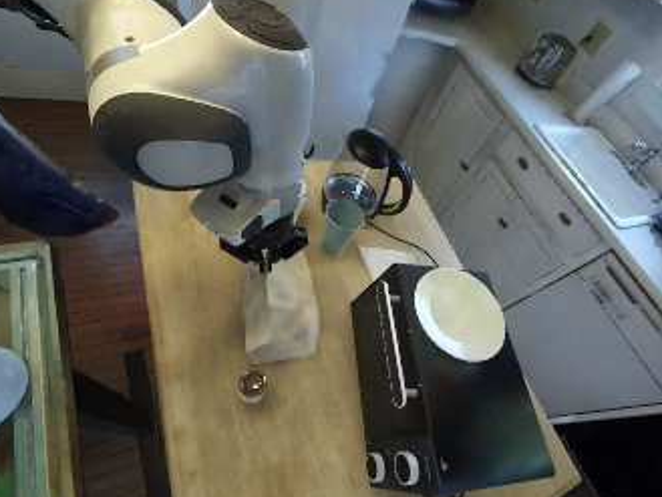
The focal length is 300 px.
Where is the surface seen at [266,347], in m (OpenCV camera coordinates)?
(-0.127, 0.206, 0.591)

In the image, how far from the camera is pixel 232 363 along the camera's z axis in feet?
1.833

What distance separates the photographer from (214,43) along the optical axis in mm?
237

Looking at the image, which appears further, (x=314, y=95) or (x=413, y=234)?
(x=314, y=95)

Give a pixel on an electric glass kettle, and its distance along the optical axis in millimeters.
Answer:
(361, 159), 686 millimeters

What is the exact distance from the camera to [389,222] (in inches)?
35.45

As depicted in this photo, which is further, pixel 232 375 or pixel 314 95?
pixel 314 95

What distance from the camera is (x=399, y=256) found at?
0.826 metres

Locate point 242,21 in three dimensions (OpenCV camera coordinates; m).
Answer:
(-0.058, -0.149, 0.237)

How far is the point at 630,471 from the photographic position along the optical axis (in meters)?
1.080

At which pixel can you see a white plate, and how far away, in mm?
[477, 330], 490 mm

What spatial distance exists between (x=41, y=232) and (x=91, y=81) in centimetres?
76.8

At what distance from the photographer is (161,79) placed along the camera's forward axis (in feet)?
0.777

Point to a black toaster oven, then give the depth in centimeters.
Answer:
(437, 405), 40.0 centimeters

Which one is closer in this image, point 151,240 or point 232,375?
point 232,375

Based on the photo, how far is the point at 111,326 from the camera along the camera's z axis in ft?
4.439

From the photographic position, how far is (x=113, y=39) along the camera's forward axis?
0.259 metres

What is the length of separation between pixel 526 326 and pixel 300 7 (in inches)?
71.11

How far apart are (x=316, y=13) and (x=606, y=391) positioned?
203.1 cm

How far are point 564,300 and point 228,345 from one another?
155.7cm
